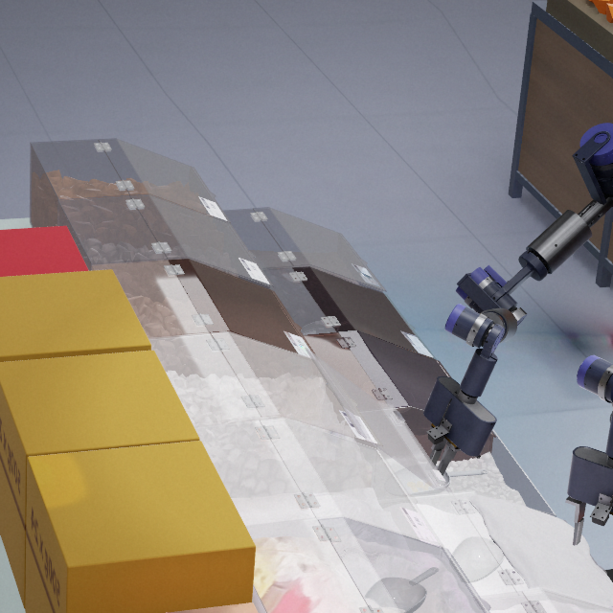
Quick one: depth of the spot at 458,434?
399 cm

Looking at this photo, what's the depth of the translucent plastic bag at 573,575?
362 cm

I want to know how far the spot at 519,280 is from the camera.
428 cm

